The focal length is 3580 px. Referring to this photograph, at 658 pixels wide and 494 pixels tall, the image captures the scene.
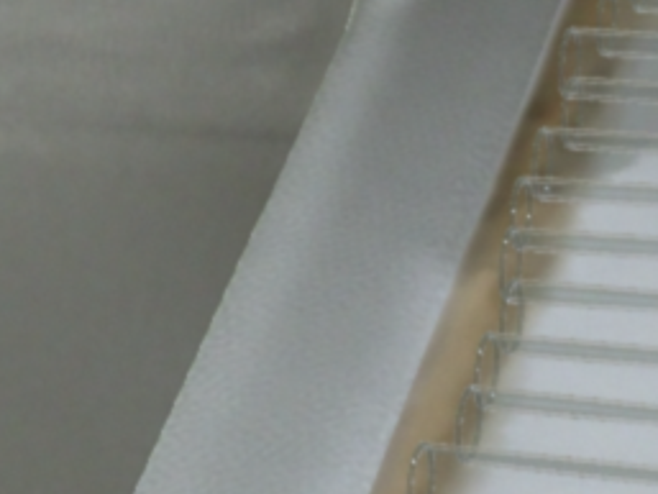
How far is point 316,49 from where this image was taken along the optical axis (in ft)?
2.103

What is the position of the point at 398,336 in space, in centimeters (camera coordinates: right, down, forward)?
(1.0, 1.3, 53.1)

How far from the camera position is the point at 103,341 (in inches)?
26.87

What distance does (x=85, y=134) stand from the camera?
65.5cm

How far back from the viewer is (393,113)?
57.2cm

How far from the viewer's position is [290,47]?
2.108ft

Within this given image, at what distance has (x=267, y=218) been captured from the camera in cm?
55.7

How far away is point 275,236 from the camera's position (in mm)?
553

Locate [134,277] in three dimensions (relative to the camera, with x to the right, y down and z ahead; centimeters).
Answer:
(-3.6, 0.6, 67.0)

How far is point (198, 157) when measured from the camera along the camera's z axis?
649 mm

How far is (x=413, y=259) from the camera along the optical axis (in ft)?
1.784
